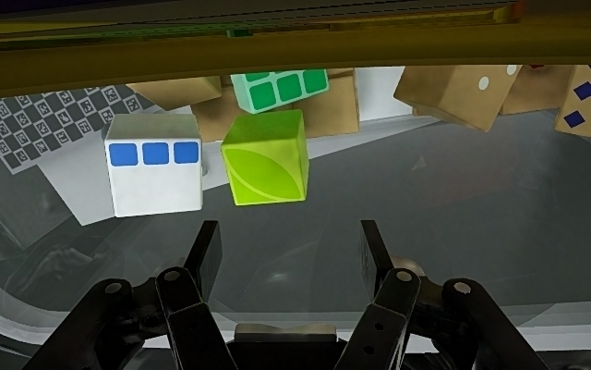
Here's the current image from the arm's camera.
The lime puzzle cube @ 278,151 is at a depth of 24.3 cm.
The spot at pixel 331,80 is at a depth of 31.4 cm.
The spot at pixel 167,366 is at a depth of 47.5 cm.
